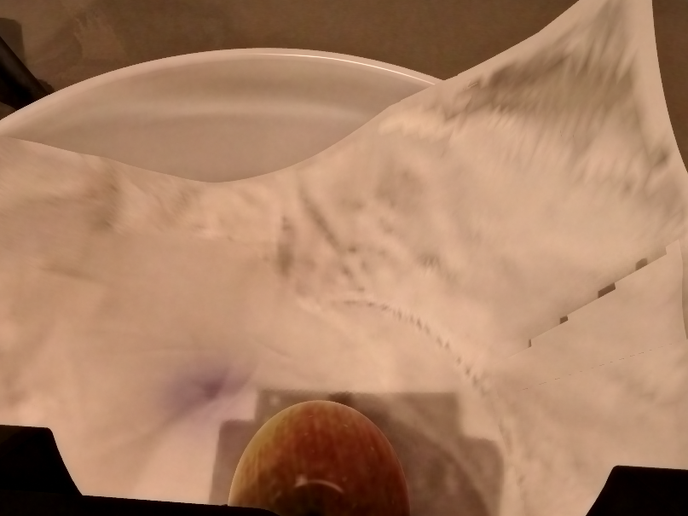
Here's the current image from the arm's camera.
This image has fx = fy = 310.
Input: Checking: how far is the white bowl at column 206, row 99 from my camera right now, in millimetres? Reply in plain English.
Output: It's 108mm away.
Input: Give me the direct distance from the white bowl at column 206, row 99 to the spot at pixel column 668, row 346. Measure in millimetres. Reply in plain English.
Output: ~157mm
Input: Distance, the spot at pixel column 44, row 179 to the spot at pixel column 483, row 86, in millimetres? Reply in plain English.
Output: Looks like 154mm.
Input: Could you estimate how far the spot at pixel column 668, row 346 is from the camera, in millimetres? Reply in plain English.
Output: It's roughly 88mm from the lens.
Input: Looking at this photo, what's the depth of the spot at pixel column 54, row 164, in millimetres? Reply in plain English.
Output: That's 106mm.
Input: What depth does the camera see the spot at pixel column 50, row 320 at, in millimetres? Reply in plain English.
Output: It's roughly 127mm from the lens.
